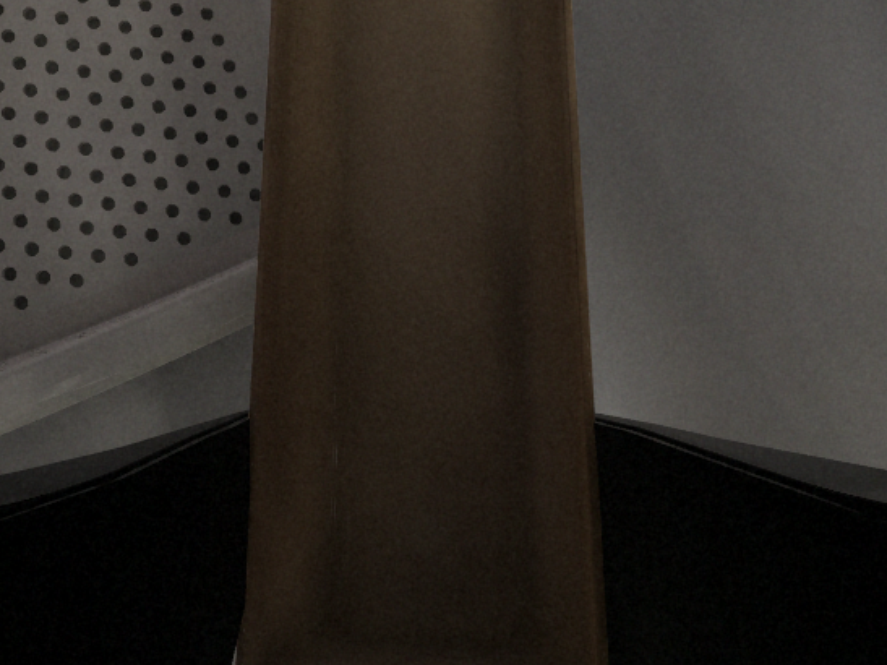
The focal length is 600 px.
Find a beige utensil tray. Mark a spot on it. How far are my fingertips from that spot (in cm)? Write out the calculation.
Where the fingertips would meet: pixel (414, 406), depth ≈ 9.9 cm
Beige utensil tray: pixel (406, 599), depth ≈ 9.6 cm
Ahead = object depth - fingertip depth = 9.6 - 9.9 = -0.3 cm
Right of the fingertips ≈ -0.1 cm
Down from the fingertips ≈ 3.1 cm
Distance = sqrt(ahead^2 + right^2 + down^2) = sqrt((-0.3)^2 + (-0.1)^2 + 3.1^2) = 3.1 cm
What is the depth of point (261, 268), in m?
0.095
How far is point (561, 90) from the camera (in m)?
0.098
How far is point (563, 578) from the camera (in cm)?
8.8
